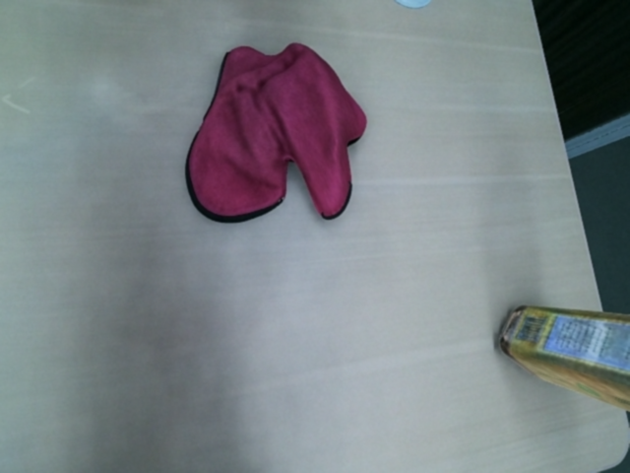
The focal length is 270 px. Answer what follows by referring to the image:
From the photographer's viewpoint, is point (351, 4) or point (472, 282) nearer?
point (472, 282)

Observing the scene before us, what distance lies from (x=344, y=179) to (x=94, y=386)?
10.26 inches

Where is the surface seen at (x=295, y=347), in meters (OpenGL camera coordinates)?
(-0.018, -0.103, -0.255)

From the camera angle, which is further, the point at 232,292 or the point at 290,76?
the point at 232,292

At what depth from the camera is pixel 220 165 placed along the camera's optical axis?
24.3cm

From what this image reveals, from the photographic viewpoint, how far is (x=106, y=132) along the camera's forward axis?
25.1cm

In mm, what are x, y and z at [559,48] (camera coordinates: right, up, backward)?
(496, 380, -557)

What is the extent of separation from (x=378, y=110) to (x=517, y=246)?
0.740ft

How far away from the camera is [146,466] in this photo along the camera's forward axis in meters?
0.22

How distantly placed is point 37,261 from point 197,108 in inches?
7.45

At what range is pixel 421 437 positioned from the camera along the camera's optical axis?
0.27m

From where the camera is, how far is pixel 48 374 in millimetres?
216

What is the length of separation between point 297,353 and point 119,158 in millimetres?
241

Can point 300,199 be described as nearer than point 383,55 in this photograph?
Yes

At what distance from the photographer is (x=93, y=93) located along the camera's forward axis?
25.3cm

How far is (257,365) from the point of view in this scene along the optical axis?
247 mm

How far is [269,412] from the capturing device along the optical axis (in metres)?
0.24

